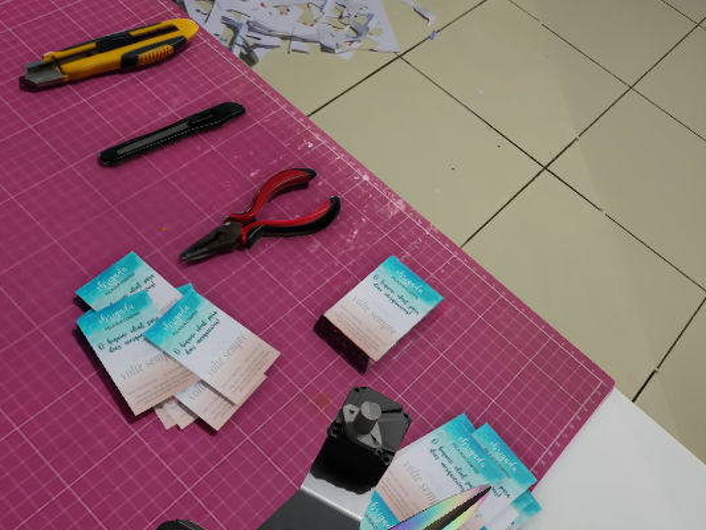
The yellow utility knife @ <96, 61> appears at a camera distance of 25.0 inches.
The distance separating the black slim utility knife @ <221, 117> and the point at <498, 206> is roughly 46.3 inches.
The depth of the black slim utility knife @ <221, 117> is 25.4 inches.
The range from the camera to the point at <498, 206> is 68.3 inches.
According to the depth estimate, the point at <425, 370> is 22.1 inches from the camera.
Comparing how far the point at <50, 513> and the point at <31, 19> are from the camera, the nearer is the point at <50, 513>.
